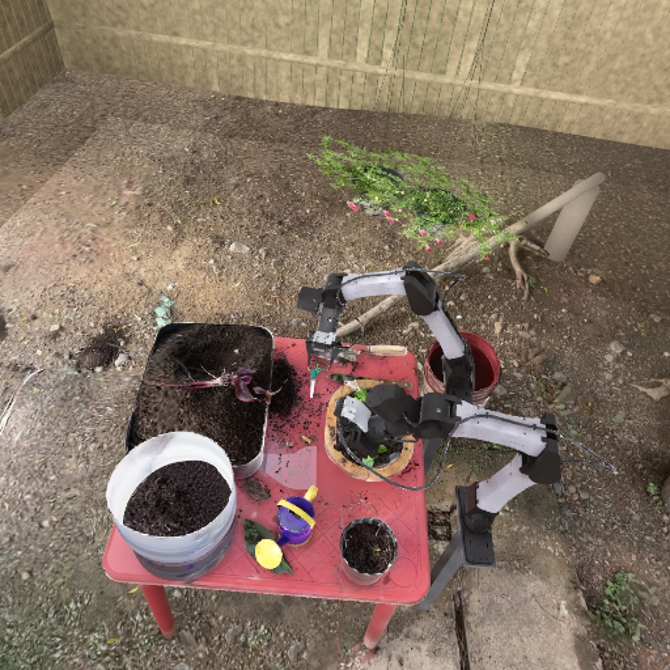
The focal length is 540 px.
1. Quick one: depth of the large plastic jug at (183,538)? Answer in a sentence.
Looking through the camera, the large plastic jug at (183,538) is about 1.05 m away.
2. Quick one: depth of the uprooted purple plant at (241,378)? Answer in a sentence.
Looking through the camera, the uprooted purple plant at (241,378) is about 1.47 m away.
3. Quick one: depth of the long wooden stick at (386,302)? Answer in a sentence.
Looking through the camera, the long wooden stick at (386,302) is about 2.73 m away.
